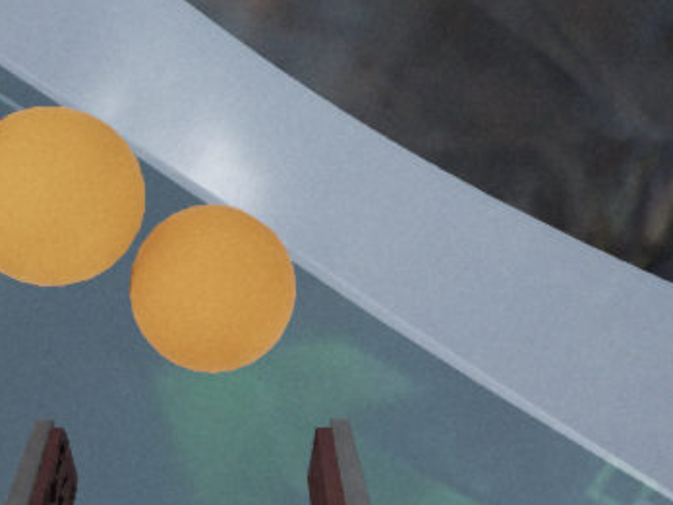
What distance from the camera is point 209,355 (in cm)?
11.6

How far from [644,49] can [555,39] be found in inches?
1.35

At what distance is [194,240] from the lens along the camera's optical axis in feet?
0.371

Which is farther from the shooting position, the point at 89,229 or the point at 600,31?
the point at 600,31

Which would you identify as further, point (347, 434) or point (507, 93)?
point (507, 93)

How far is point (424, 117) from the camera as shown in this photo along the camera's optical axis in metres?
0.183

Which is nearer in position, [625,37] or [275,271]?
[275,271]

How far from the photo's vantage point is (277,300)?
120mm

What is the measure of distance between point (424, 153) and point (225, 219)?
0.291 ft

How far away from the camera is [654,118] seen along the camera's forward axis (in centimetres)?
21.4

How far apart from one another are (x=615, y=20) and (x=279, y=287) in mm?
156

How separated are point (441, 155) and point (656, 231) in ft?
0.300

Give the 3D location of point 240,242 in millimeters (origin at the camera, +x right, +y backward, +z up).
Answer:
(-21, -116, 2)

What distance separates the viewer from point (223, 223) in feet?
0.386

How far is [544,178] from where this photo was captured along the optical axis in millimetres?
204

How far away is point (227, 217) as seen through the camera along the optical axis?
12.0 centimetres

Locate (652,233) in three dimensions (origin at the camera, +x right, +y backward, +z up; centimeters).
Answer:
(11.1, -22.6, 0.8)
